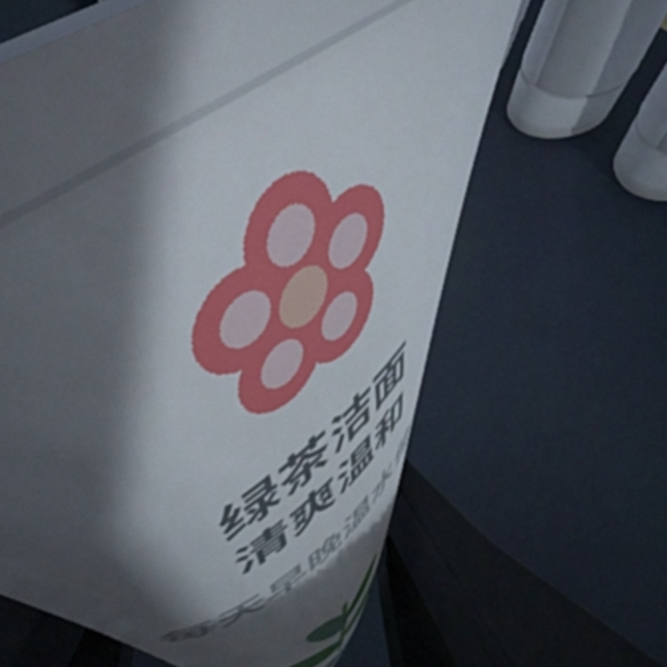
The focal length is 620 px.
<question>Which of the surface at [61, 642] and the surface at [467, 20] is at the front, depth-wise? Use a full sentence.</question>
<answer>For the surface at [61, 642] versus the surface at [467, 20], closer to the camera is the surface at [467, 20].</answer>
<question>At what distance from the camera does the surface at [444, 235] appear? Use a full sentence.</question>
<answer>The surface at [444, 235] lies at roughly 0.056 metres from the camera.</answer>
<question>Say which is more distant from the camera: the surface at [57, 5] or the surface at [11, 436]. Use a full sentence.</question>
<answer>Between the surface at [11, 436] and the surface at [57, 5], the one that lies farther from the camera is the surface at [57, 5].</answer>
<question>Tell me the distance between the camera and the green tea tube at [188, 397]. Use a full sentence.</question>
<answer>The distance from the camera to the green tea tube at [188, 397] is 0.038 metres.</answer>
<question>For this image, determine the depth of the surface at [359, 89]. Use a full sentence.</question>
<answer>The depth of the surface at [359, 89] is 0.037 metres.</answer>
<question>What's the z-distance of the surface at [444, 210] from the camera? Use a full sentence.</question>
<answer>Seen from the camera, the surface at [444, 210] lies at a depth of 0.053 metres.</answer>
